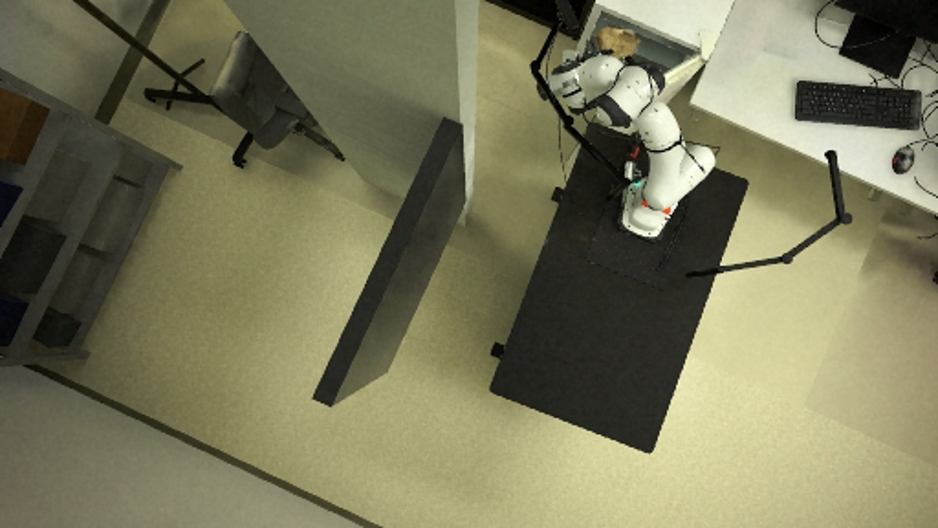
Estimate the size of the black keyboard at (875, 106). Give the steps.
Physical span ~ 48.7 cm
Opposite edges: (795, 100), (921, 110)
Apparent span = sqrt((921 - 795)**2 + (110 - 100)**2) = 126 px
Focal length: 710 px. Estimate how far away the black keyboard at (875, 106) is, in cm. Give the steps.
Depth = focal length * physical span / apparent span = 710 * 48.7 / 126 = 274.4 cm
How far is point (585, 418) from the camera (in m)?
2.551
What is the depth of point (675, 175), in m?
2.143
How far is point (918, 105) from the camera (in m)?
2.738
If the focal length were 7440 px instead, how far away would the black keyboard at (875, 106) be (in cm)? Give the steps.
Depth = focal length * physical span / apparent span = 7440 * 48.7 / 126 = 2875.6 cm
